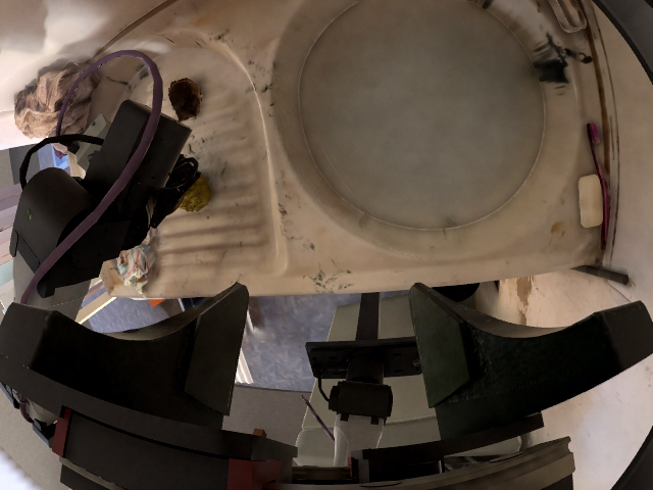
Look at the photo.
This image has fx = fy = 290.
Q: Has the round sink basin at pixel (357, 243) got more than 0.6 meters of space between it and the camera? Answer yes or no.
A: no
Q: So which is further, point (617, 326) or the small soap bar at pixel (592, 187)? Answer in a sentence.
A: The small soap bar at pixel (592, 187) is deeper.
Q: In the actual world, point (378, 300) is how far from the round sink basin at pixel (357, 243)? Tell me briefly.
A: Just about 0.257 meters.
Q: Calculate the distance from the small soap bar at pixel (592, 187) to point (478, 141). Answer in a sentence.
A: The distance is about 0.202 meters.
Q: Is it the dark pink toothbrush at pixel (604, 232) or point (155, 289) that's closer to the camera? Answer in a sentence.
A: The dark pink toothbrush at pixel (604, 232) is the nearer one.
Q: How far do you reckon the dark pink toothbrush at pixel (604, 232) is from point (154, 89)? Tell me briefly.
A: 0.574 meters or so.
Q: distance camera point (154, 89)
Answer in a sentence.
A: It's 0.136 meters away.
